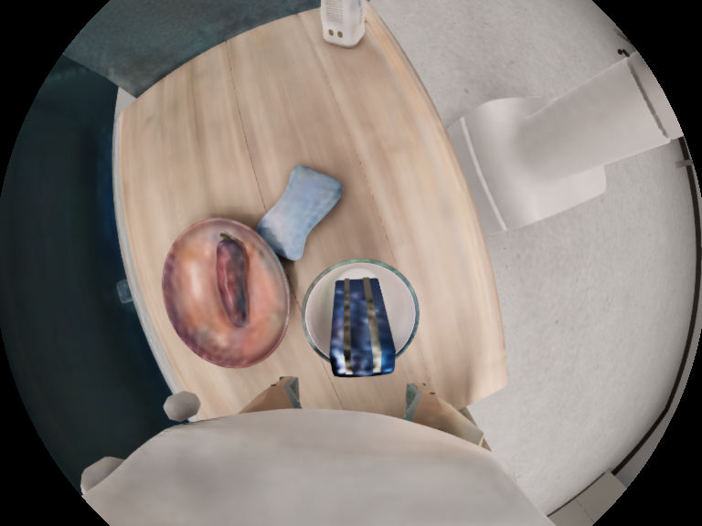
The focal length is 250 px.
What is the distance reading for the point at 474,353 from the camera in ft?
1.126

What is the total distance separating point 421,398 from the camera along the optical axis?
105 mm

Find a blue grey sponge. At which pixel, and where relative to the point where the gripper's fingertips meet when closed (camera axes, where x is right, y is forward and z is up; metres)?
[299,195], offset (-0.067, 0.149, 0.182)

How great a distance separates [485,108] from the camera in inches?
19.51

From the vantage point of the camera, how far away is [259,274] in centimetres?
32.4

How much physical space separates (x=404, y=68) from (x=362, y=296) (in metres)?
0.365

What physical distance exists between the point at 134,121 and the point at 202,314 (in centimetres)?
43.8

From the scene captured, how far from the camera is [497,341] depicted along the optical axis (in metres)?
0.342

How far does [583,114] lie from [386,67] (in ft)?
1.192

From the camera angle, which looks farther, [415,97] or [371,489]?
[415,97]

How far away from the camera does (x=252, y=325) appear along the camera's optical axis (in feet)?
1.081

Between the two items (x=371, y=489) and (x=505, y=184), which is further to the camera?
(x=505, y=184)

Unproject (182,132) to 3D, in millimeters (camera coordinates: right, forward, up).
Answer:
(-294, 316, 227)

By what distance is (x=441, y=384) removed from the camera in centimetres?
34.8

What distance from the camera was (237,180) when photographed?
0.323m

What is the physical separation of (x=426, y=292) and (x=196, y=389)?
439mm

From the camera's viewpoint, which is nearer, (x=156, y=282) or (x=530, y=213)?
(x=156, y=282)

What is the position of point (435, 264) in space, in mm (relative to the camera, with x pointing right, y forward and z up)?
(119, 332, -2)
